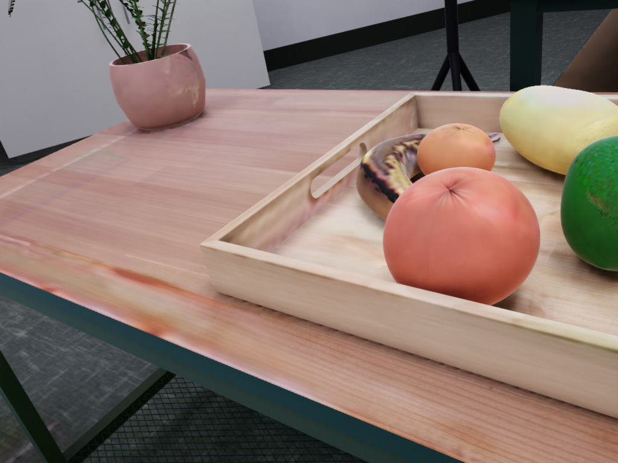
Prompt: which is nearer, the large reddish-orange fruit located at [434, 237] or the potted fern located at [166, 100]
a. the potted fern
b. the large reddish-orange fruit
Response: b.

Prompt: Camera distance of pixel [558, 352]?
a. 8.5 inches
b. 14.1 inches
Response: a.

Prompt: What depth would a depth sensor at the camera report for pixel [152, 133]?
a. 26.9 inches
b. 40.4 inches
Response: a.

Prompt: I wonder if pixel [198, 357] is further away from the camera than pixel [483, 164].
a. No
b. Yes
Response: a.

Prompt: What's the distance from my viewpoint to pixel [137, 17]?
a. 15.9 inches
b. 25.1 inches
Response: b.

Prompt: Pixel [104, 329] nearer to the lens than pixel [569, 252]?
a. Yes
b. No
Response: b.

